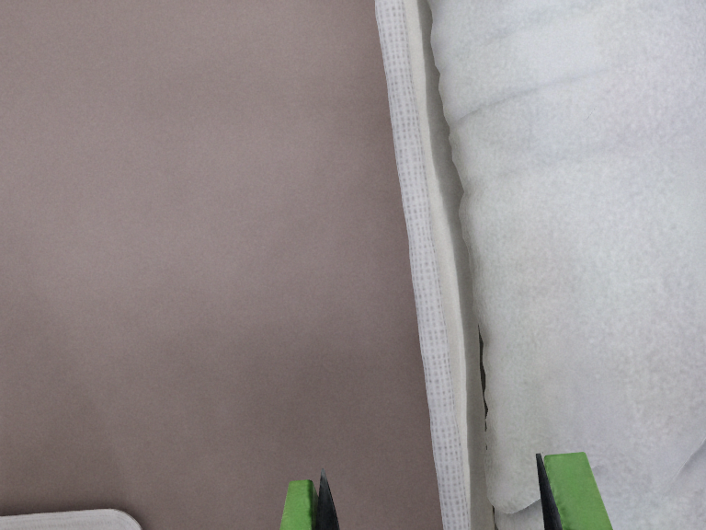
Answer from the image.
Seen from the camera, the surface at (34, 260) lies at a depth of 34cm.
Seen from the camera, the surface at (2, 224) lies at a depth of 35cm.
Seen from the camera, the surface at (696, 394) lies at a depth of 23cm.
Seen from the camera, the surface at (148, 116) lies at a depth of 34cm.
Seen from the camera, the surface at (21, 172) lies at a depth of 34cm.
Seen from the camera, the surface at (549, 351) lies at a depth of 24cm.
